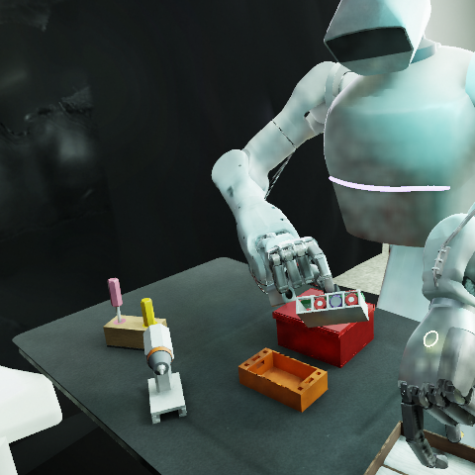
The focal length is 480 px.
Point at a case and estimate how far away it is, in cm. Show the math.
Pixel: (267, 371)
Endpoints: (242, 363), (321, 394)
Apparent size = √((321 - 242)² + (394 - 363)²) = 85 px
Actual size ≈ 14.9 cm
Depth = focal length · actual size / apparent size = 480 · 14.9 / 85 = 84.1 cm
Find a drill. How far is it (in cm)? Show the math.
Pixel: (169, 399)
Endpoints: (152, 324), (168, 411)
Apparent size = √((168 - 152)² + (411 - 324)²) = 88 px
Actual size ≈ 14.1 cm
Depth = focal length · actual size / apparent size = 480 · 14.1 / 88 = 76.9 cm
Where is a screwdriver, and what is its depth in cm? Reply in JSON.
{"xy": [145, 305], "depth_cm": 96.7}
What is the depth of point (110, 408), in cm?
82.1
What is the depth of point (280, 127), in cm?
114.4
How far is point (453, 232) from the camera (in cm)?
53.1
